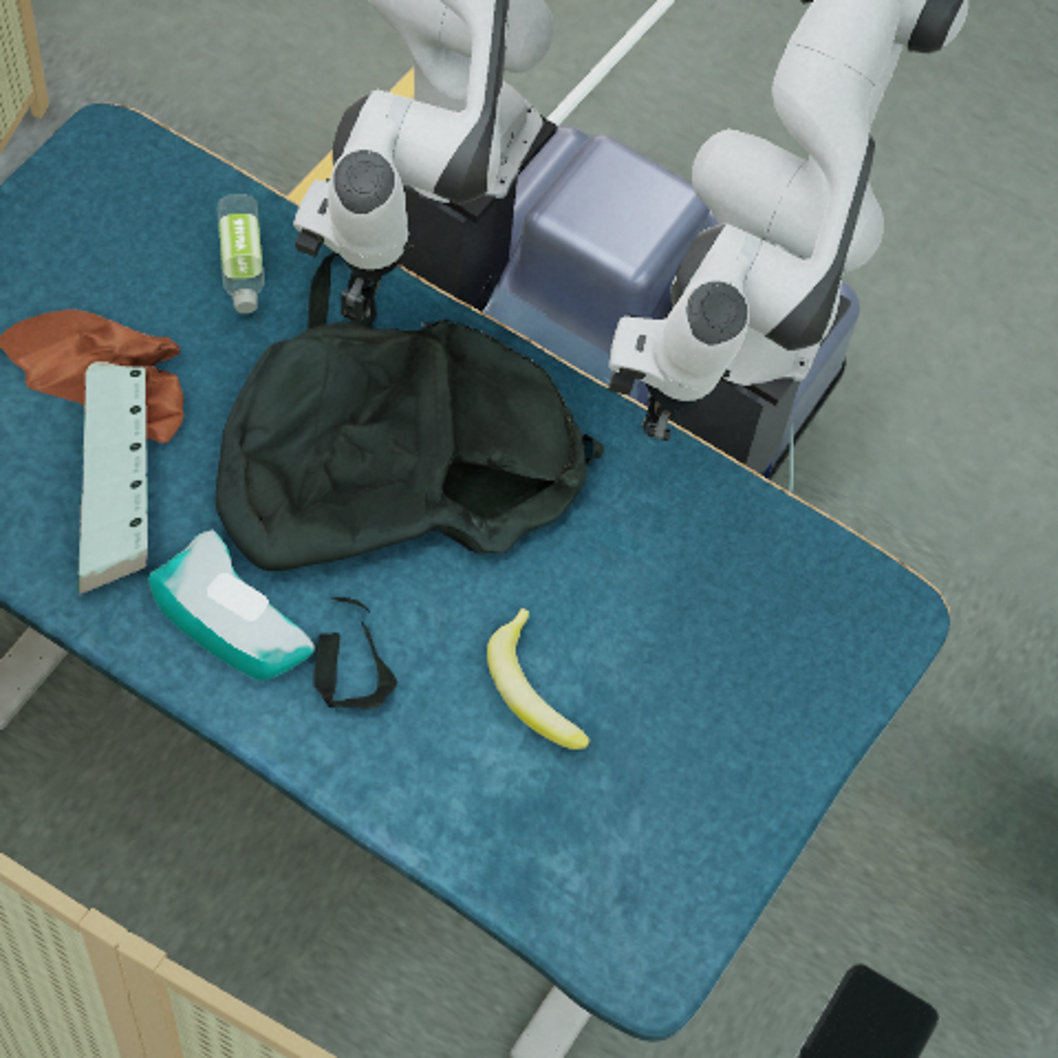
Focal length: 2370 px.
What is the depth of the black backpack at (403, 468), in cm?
312.3
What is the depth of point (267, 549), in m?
2.993
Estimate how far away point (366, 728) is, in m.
2.949
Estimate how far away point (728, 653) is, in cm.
306.4
